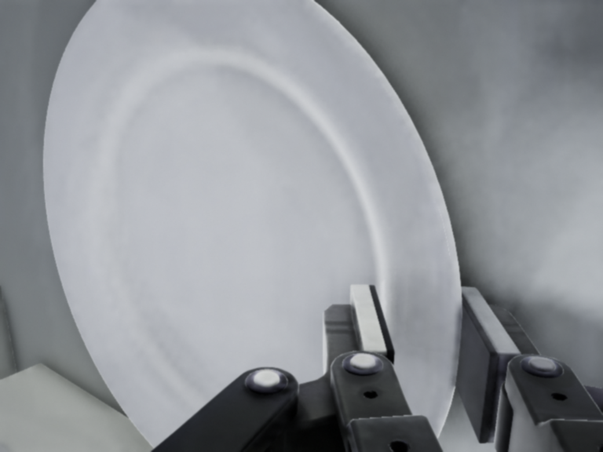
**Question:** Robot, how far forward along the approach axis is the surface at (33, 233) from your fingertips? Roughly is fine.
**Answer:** 15cm

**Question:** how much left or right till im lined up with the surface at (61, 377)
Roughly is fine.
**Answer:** 16cm to the left

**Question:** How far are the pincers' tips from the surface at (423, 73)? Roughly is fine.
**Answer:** 6cm

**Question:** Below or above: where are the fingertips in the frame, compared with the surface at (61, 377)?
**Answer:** above

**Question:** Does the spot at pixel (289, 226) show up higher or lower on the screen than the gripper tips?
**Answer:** higher

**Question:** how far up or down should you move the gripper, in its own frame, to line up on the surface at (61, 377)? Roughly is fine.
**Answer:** 11cm down

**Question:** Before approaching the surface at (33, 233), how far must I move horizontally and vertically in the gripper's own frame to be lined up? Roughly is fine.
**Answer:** 17cm to the left; 3cm down

